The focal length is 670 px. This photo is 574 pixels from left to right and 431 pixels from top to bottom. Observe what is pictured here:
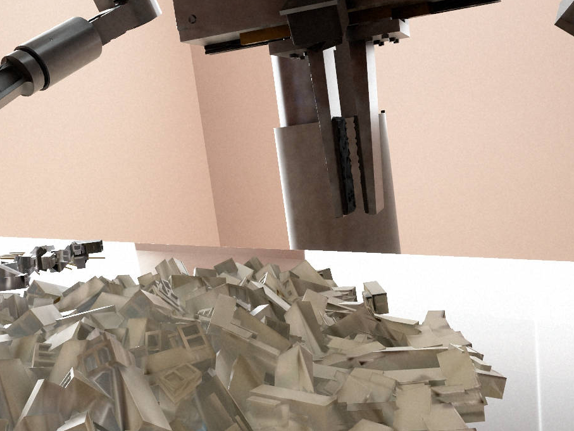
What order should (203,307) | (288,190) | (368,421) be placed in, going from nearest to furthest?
(368,421), (203,307), (288,190)

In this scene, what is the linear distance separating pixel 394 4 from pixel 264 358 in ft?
0.637

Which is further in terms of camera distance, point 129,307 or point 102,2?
point 102,2

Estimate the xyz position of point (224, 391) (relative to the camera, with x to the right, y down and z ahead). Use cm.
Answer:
(-1.9, 5.4, 20.4)

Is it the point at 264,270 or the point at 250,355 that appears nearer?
the point at 250,355

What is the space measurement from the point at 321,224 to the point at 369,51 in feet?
1.851

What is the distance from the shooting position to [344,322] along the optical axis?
28.3cm

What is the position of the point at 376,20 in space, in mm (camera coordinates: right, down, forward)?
(44, -95, 330)

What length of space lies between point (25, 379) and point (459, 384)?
5.30 inches

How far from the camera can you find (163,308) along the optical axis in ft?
0.815

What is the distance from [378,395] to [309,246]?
0.702 metres

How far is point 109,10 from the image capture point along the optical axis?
1.137 meters

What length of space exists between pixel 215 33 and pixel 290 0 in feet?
0.194

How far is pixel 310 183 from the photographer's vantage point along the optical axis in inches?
35.48

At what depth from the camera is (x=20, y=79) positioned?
3.219ft

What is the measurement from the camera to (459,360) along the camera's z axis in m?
0.234

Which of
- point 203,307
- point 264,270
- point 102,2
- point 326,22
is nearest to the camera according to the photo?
point 203,307

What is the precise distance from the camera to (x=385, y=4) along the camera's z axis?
33.4 cm

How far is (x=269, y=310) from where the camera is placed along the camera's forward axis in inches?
10.72

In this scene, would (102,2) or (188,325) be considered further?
(102,2)

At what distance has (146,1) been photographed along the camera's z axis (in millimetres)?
1157

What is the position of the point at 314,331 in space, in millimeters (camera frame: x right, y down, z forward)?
(11, 47, 272)

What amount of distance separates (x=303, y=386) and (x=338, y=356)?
0.042m
